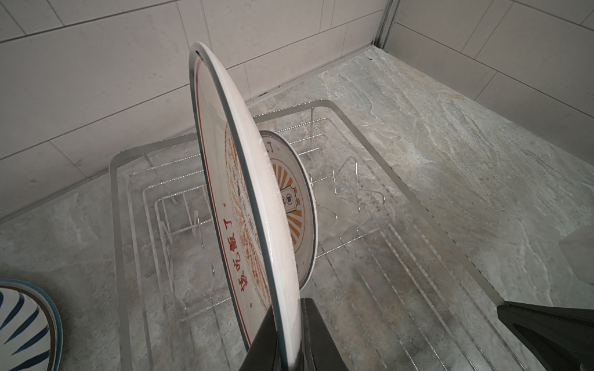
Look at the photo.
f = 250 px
1. What's the fingertip-to-target distance if the target is the dish rack located at <490, 293>?
~239 millimetres.
